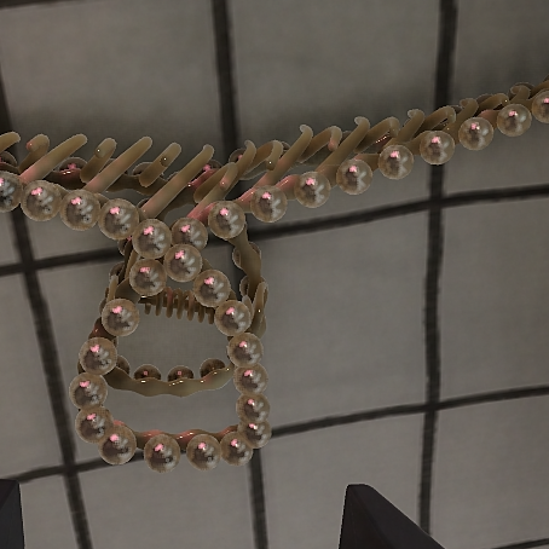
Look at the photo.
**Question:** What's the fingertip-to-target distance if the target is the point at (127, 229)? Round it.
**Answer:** 4 centimeters.

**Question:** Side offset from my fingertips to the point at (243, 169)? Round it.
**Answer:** Right 1 centimeter.

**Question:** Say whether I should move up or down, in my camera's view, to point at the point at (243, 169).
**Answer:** Up.

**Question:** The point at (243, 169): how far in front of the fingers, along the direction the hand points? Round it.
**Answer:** 3 centimeters.

